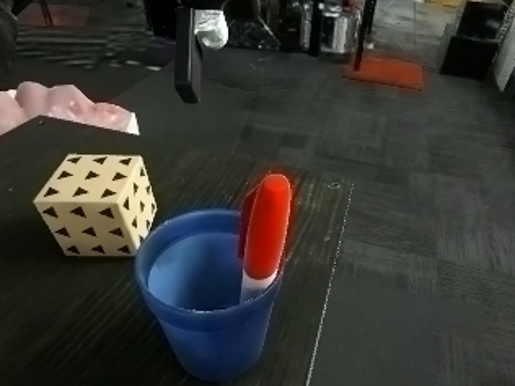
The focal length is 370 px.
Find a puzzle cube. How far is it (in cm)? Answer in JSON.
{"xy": [100, 191], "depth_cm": 26.1}
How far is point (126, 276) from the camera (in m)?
0.28
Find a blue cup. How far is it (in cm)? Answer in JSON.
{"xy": [201, 307], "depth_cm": 25.7}
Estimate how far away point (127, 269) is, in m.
0.28
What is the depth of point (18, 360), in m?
0.23
